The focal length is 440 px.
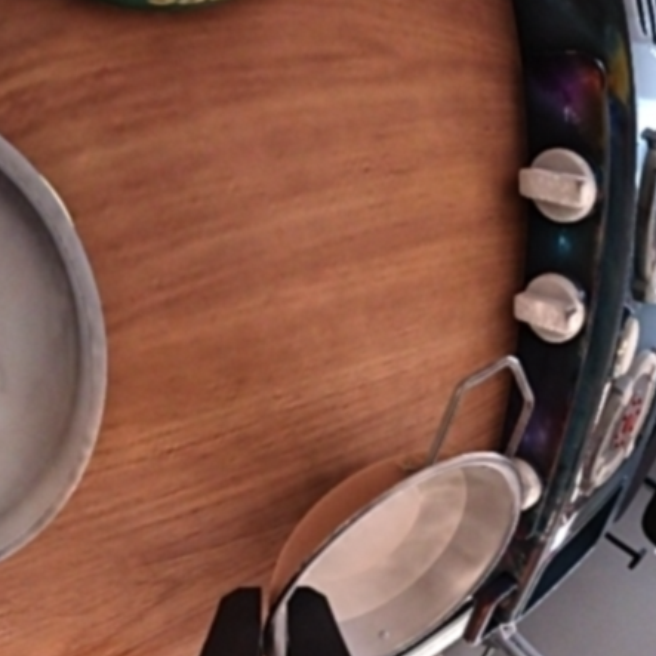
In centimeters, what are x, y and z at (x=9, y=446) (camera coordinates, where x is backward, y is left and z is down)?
(-4.8, 4.3, 1.5)

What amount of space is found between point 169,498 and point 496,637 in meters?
0.454

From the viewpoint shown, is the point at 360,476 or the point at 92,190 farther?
the point at 360,476

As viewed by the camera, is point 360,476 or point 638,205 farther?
point 638,205

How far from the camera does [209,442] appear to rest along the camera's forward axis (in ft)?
0.401

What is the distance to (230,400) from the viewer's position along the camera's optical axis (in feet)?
0.401

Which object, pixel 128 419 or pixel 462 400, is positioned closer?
pixel 128 419

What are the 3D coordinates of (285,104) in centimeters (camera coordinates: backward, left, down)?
(-10.5, 0.9, -5.8)

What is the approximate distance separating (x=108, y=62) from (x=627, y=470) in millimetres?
355

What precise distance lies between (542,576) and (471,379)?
0.279m

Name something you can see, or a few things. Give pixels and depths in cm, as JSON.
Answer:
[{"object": "dark blue toy stove", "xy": [633, 114], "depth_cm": 12.1}, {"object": "round metal container", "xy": [399, 553], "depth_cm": 15.7}]

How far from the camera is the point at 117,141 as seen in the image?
8.6cm

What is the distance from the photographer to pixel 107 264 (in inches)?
3.66

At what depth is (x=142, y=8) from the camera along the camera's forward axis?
0.251 ft

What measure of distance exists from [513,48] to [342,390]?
0.149 m

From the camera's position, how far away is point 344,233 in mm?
126

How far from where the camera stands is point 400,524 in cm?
15.3

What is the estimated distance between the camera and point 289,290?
12.2cm
